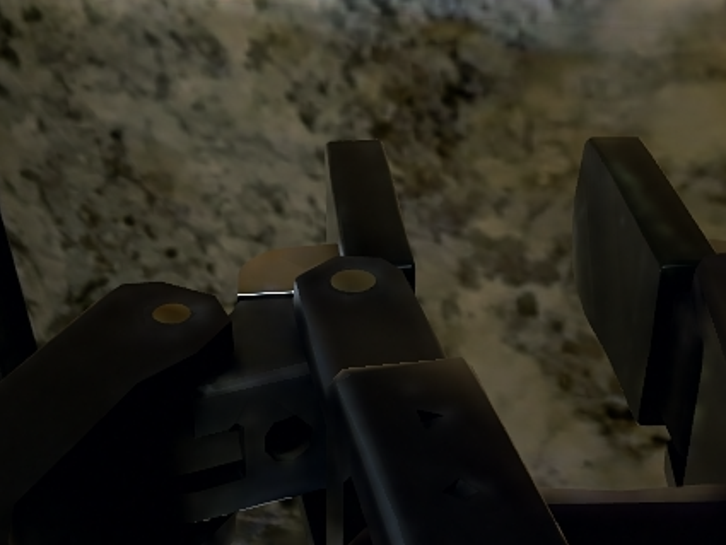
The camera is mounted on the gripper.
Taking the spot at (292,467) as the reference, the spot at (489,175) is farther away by 19.0 cm.
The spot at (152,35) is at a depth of 31.8 cm.
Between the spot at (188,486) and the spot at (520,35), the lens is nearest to the spot at (188,486).
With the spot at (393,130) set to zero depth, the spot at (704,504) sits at -21.5 cm.
